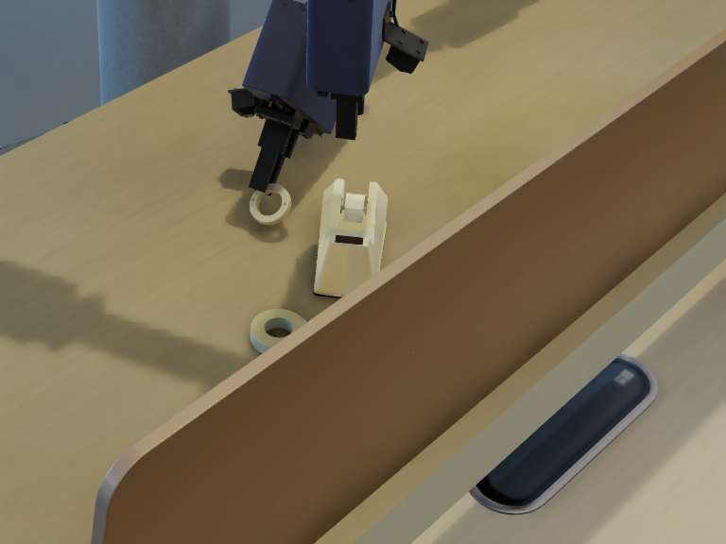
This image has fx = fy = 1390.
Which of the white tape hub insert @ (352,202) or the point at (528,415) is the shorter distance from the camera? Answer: The nearer one is the point at (528,415).
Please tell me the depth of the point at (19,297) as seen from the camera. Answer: 117.7 centimetres or so.
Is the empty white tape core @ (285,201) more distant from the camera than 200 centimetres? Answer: no
